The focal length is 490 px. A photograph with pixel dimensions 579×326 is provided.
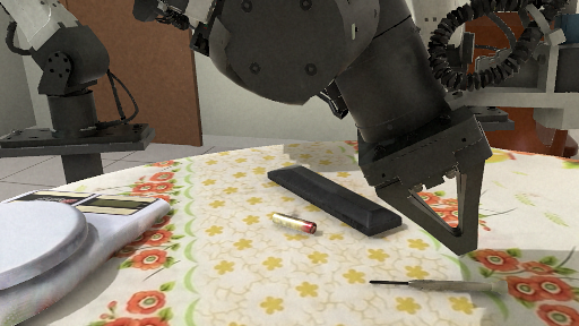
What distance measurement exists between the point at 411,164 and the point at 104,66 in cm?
57.1

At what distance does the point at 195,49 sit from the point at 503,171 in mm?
382

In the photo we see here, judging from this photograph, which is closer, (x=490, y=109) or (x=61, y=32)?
(x=61, y=32)

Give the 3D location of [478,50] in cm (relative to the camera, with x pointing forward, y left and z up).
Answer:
(121.9, -47.4, 28.2)

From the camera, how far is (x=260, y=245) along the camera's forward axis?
401mm

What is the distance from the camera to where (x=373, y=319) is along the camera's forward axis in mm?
304

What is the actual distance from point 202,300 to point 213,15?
35.9 cm

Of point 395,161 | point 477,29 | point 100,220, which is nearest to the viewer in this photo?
point 395,161

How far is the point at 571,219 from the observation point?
1.389ft

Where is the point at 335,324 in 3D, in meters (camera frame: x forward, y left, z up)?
(0.301, -0.028, -0.100)

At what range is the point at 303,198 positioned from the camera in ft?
1.584

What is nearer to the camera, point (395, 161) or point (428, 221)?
point (395, 161)

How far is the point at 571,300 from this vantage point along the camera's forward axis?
12.37 inches

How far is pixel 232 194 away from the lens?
20.03 inches

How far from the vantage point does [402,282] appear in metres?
0.334

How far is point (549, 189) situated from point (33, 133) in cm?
68.9

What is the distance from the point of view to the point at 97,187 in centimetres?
54.3

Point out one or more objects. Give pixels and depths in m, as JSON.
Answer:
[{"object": "gold red battery", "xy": [300, 224], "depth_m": 0.417}, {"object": "small silver screwdriver", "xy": [502, 288], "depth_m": 0.319}, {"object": "long black bar", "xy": [346, 199], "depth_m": 0.438}]
